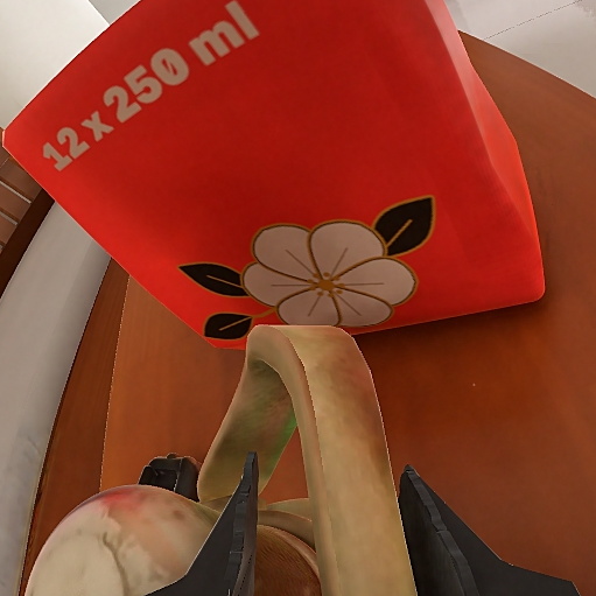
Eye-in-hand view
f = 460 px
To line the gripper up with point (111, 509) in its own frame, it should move 4.3 cm left and 1.9 cm down.
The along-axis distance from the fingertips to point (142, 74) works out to 13.7 cm.
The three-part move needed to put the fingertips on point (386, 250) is 4.5 cm right, 0.6 cm up and 17.1 cm forward.
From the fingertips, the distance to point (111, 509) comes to 4.8 cm.
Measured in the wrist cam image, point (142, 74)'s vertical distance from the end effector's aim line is 9.2 cm up.
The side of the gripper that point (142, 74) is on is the left.
